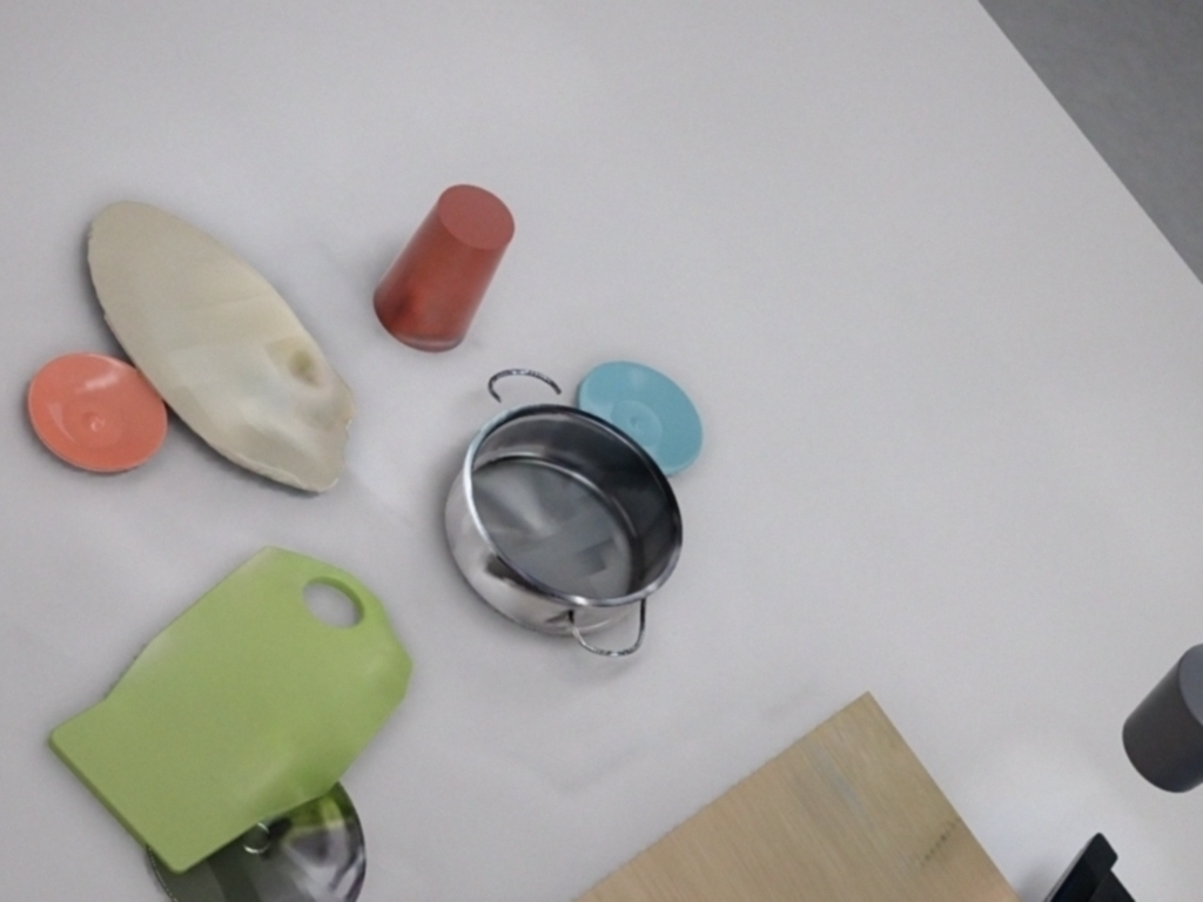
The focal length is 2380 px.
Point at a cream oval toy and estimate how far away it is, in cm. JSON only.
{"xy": [206, 317], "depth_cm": 95.7}
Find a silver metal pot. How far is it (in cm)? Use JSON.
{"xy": [615, 534], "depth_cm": 99.9}
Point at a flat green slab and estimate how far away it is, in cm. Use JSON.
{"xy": [248, 753], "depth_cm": 85.9}
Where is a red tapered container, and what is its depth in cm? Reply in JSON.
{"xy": [438, 271], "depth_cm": 98.0}
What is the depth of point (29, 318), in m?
0.936
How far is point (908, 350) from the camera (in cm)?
114.5
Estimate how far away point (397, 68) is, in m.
1.106
